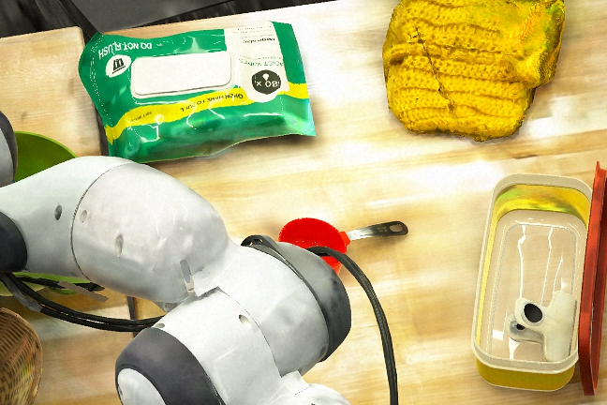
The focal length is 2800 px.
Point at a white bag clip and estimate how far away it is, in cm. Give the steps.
Location: (544, 332)
Endpoints: (505, 319), (574, 329)
Apparent size = √((574 - 505)² + (329 - 319)²) = 70 px
Physical size ≈ 7.1 cm
Depth = focal length · physical size / apparent size = 2800 · 7.1 / 70 = 284.0 cm
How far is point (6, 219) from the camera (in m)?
2.412
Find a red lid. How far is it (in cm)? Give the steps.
Location: (599, 277)
Endpoints: (584, 394), (604, 169)
Apparent size = √((604 - 584)² + (394 - 169)²) = 226 px
Physical size ≈ 23.8 cm
Depth = focal length · physical size / apparent size = 2800 · 23.8 / 226 = 294.9 cm
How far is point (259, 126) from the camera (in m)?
3.041
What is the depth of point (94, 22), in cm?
412.2
